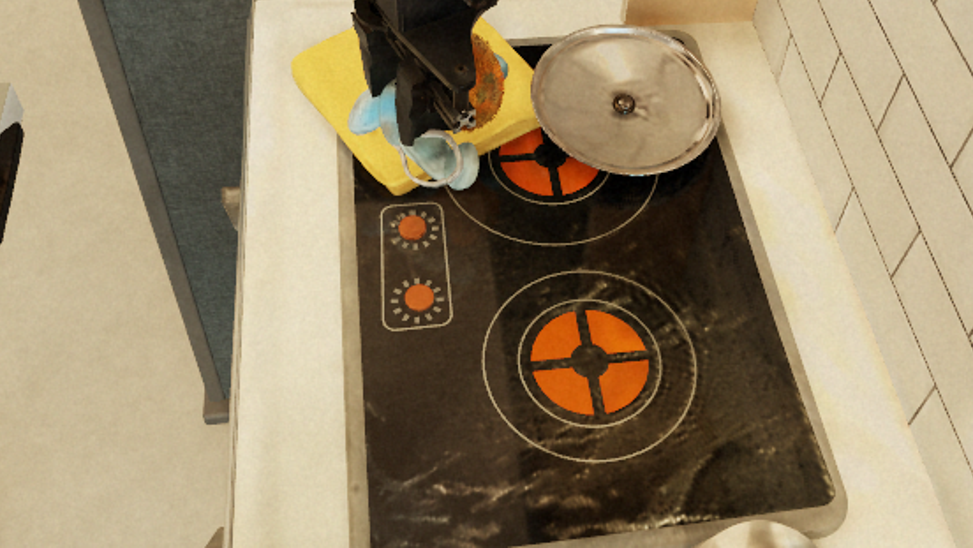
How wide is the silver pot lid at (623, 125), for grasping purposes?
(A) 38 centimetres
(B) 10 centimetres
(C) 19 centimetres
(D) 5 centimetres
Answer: (B)
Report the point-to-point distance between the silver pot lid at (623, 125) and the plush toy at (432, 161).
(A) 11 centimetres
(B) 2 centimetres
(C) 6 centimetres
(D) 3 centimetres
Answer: (A)
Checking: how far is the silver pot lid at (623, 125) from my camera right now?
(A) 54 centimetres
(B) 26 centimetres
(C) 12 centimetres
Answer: (A)
